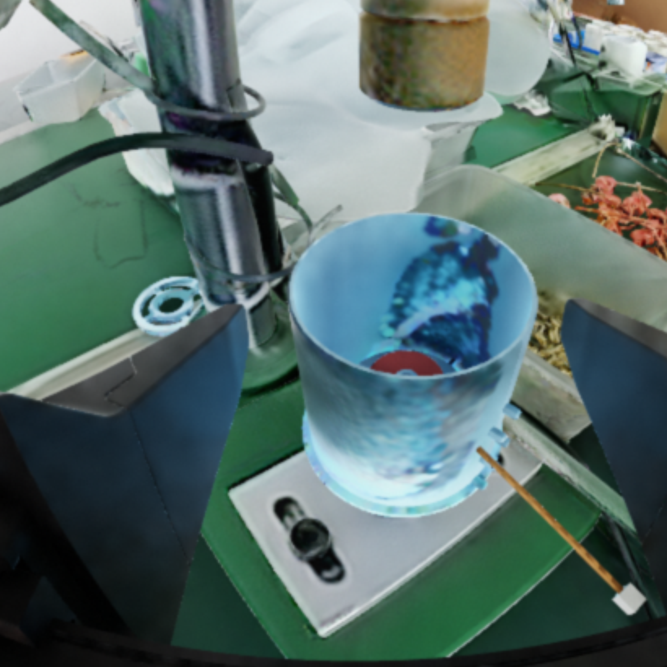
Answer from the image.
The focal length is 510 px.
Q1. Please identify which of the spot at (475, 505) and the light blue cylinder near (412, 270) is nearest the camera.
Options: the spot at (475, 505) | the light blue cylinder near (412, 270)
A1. the light blue cylinder near (412, 270)

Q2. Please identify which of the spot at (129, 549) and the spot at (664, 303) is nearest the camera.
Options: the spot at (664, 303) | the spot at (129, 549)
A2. the spot at (129, 549)

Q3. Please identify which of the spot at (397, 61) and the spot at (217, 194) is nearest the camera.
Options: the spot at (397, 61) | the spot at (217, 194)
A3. the spot at (397, 61)

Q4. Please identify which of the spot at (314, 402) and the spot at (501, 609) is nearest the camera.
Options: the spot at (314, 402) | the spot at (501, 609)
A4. the spot at (314, 402)

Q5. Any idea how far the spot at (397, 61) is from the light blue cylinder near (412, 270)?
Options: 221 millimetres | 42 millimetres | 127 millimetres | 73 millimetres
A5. 73 millimetres

